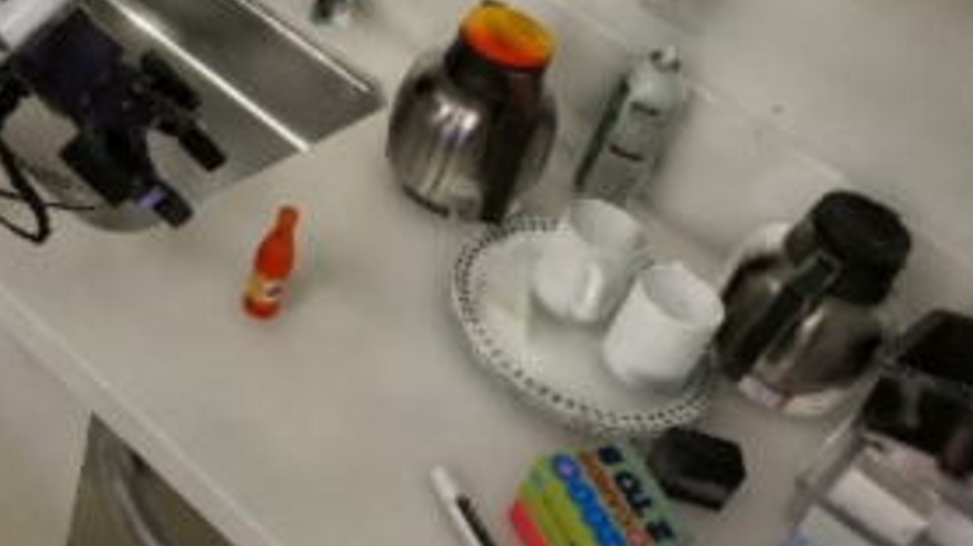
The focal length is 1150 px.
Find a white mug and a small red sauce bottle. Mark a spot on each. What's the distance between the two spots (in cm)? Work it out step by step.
White mug: at (677, 337), depth ~ 95.4 cm
Small red sauce bottle: at (278, 274), depth ~ 93.3 cm
Gap across the image ~ 33.3 cm
Depth gap = 95.4 - 93.3 = 2.1 cm
Straight-line distance = sqrt(gap across the image**2 + depth gap**2) = sqrt(33.3**2 + 2.1**2) = 33.4 cm
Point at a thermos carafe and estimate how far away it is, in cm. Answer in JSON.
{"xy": [792, 351], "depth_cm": 101.6}
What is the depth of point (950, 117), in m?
1.05
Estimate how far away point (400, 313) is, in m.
1.02
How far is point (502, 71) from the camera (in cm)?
105.7
